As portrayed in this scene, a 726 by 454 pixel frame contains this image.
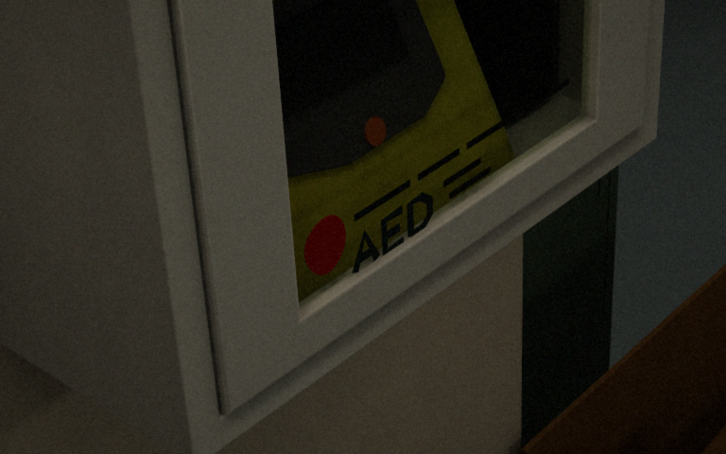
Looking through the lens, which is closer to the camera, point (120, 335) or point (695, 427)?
point (120, 335)

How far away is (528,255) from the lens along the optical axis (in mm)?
1799

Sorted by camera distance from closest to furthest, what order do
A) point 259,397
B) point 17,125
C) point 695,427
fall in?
point 17,125
point 259,397
point 695,427

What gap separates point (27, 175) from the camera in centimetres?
86.8

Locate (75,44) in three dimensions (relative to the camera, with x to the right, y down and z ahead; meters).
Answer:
(-0.139, -0.088, 0.777)

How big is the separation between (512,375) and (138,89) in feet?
2.62

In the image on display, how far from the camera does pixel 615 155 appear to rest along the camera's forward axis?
1.12m

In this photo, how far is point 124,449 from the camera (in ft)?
3.65

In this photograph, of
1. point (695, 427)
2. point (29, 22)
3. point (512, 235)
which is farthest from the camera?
point (695, 427)

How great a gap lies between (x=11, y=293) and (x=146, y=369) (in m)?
0.12

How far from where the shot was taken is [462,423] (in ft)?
4.76

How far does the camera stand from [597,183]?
1.86m

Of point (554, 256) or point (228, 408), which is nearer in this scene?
point (228, 408)

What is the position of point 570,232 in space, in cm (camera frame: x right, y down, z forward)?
(23.9, 0.6, 185.1)

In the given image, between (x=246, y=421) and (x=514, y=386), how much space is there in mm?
629

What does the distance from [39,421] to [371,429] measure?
0.37 m

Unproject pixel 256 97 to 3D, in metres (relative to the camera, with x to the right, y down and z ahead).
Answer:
(-0.054, -0.065, 0.810)

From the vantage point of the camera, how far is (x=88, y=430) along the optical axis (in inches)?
42.43

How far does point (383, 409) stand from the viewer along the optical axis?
1.34 m

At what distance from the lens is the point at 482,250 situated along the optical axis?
1.03 meters

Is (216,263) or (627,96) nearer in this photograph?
(216,263)

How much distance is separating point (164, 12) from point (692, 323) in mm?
1067

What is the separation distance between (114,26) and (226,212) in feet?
0.41
